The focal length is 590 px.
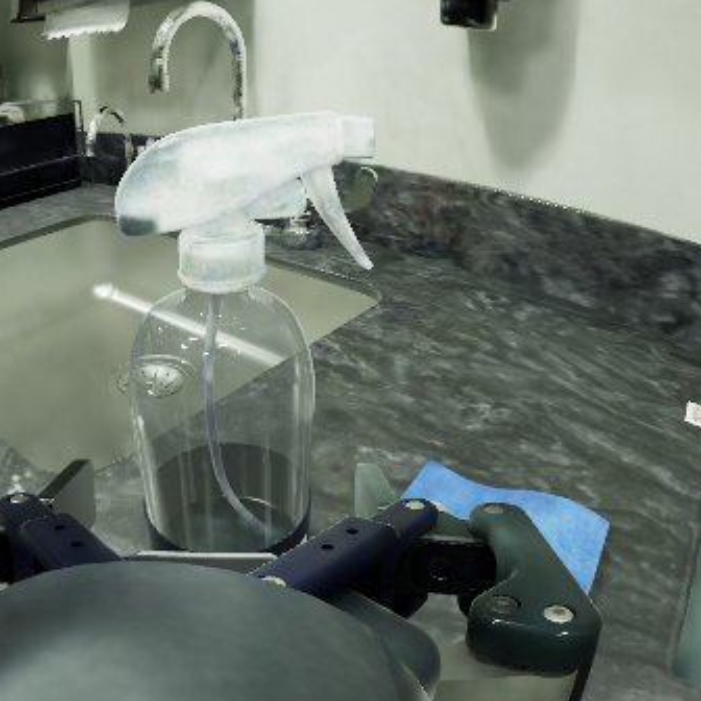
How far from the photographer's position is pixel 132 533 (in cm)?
29.7

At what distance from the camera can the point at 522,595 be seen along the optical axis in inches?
3.82

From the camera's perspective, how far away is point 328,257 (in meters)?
0.70

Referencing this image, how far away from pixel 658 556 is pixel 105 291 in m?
0.85

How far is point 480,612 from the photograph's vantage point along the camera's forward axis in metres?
0.09

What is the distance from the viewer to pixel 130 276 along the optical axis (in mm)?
867

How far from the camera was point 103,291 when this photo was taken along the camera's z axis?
2.924ft

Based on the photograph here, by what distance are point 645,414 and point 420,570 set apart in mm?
378

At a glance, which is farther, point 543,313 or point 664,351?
point 543,313

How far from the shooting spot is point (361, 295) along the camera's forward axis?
0.65 meters

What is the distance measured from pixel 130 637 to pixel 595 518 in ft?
1.02

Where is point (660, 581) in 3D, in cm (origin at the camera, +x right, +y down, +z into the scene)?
(18.0, 12.7, 29.0)

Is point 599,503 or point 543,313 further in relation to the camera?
point 543,313

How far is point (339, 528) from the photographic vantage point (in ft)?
0.38

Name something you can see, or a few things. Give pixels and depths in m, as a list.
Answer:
- paper towel (105, 13): 0.654 m
- gooseneck faucet spout (236, 44): 0.652 m
- clear soap bottle (236, 426): 0.199 m

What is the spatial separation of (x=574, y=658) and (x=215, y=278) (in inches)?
6.11

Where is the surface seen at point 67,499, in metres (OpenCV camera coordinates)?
(-0.077, 0.042, 0.147)

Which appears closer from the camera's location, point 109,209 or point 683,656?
point 683,656
